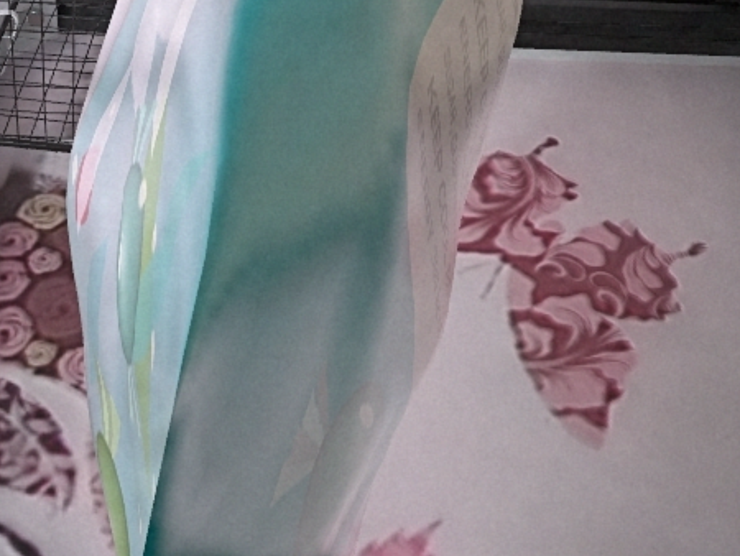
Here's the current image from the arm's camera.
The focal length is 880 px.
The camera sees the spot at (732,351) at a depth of 422 mm.
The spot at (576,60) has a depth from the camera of 569 mm.
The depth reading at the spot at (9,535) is 295 mm.
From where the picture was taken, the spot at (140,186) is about 47 mm away.
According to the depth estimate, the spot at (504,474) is 355 mm from the camera.
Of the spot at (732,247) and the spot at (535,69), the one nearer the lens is the spot at (732,247).
